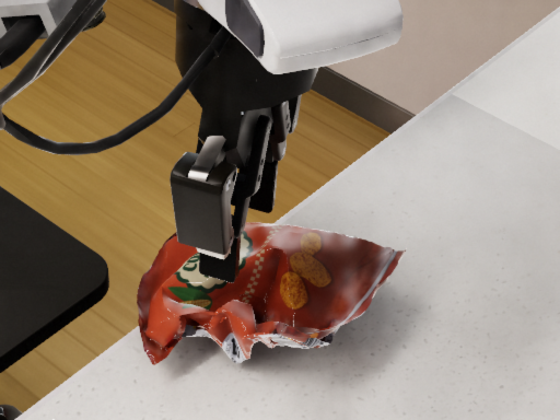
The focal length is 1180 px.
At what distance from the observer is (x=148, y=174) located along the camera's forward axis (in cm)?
211.2

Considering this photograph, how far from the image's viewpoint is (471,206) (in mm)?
805

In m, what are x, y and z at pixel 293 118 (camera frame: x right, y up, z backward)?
(0.008, 0.052, -0.672)

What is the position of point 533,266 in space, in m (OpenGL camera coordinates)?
(0.164, -0.036, -0.765)

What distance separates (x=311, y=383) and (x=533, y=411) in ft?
0.421

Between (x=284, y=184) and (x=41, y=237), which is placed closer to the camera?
(x=41, y=237)

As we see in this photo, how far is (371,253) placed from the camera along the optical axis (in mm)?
715

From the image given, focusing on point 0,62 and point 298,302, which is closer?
point 0,62

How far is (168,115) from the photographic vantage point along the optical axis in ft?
7.350

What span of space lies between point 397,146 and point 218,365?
0.242m

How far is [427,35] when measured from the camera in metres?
2.063

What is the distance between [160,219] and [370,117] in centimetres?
47.9

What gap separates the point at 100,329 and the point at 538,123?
1.099 meters

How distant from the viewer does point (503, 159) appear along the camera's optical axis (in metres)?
0.844

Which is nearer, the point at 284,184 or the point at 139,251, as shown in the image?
the point at 139,251

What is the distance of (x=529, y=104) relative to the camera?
89.4 centimetres

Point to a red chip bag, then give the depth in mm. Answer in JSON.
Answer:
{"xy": [328, 284], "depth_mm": 687}

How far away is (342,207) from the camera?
31.36 inches
